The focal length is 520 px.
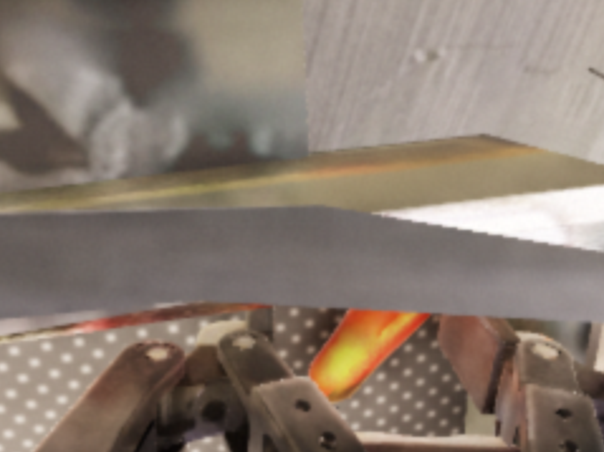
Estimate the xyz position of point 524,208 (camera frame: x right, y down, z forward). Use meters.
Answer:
(0.044, -0.002, 0.110)

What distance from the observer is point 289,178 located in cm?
14.0

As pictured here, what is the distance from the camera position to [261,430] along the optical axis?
0.090 meters

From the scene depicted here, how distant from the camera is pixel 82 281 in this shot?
0.68 inches

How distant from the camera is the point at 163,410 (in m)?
0.104

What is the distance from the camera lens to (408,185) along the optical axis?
0.124 meters

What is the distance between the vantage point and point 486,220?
4.30 inches

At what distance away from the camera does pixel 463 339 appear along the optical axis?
0.147m

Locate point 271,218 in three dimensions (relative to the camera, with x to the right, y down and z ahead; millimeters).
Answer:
(-2, 0, 24)

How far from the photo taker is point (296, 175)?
0.466 feet

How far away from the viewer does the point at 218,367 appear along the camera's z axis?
0.369ft

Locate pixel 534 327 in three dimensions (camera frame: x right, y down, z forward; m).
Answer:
(0.066, 0.031, 0.153)
